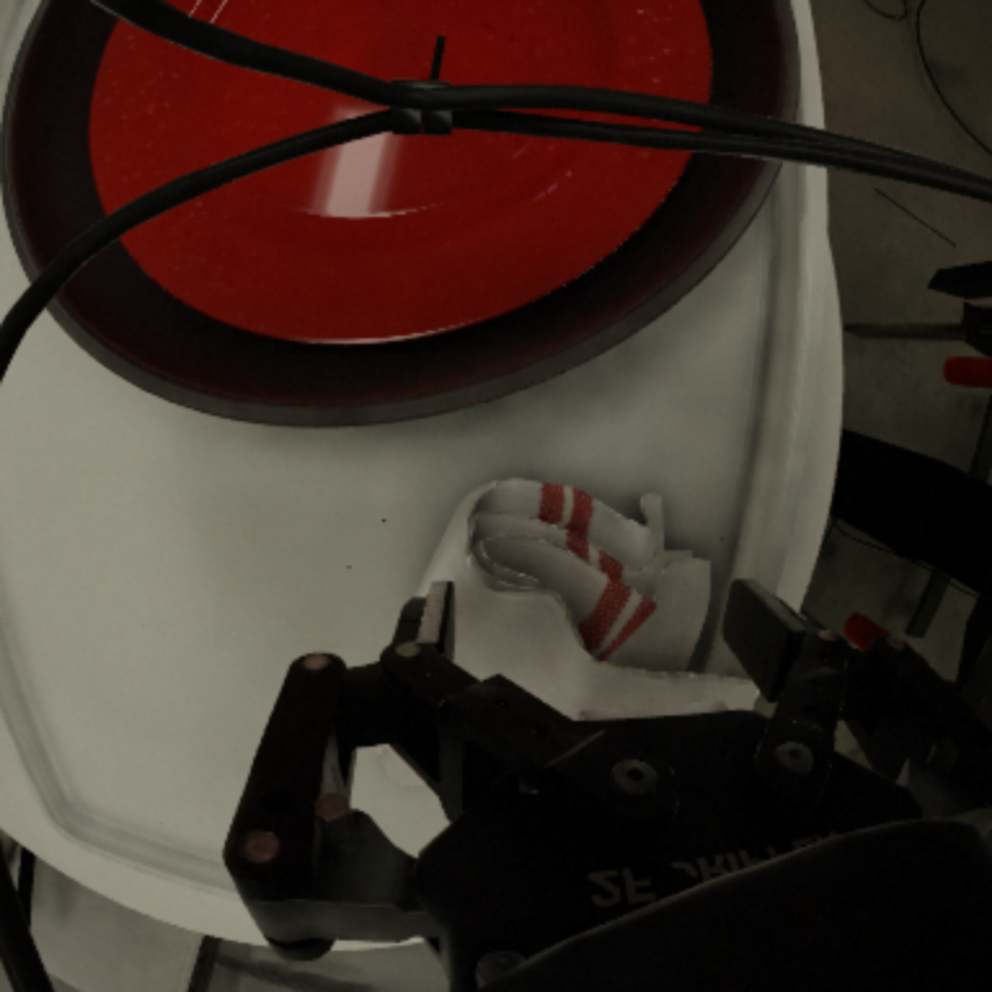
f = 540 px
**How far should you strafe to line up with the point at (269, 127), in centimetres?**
left by 12.0 cm

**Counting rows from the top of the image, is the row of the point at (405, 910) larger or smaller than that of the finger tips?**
larger

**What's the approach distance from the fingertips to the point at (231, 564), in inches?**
2.3 in

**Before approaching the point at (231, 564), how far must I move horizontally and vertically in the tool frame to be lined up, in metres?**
left by 0.151 m, down by 0.018 m

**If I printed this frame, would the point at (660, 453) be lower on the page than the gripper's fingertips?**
no

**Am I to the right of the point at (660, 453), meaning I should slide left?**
no

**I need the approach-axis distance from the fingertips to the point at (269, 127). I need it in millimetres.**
50 mm

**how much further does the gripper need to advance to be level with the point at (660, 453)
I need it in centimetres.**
5.8 cm

